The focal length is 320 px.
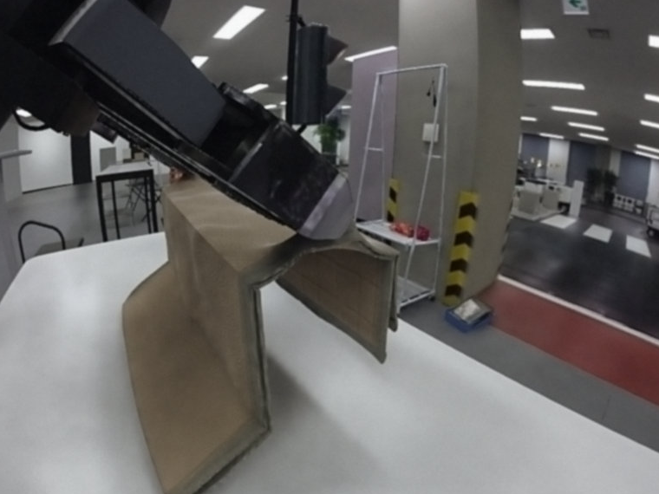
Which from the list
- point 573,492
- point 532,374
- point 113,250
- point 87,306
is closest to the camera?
point 573,492

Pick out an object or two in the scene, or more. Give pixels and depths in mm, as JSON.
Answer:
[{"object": "blue bin", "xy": [478, 310], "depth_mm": 1797}, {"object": "brown towel", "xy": [212, 342], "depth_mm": 245}, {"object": "rack", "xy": [402, 291], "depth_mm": 1874}]

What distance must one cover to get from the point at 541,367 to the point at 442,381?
1.60 metres

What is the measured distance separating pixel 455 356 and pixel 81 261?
28.87 inches

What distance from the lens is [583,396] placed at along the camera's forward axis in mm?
1104

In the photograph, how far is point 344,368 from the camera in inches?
12.58

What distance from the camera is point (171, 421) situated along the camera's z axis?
199mm

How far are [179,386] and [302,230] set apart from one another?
20.2cm

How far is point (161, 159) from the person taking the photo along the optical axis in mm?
348

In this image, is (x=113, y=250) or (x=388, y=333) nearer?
(x=388, y=333)

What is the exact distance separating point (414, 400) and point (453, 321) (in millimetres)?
1734

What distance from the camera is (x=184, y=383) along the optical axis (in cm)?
22.6

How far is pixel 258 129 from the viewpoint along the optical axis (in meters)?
0.09

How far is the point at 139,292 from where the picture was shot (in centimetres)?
39.4

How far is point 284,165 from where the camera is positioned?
0.10 m

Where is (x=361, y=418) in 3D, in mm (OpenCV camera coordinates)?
(28, 154, 253)

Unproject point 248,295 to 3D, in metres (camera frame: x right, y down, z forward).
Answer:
(-0.037, 0.023, 0.141)
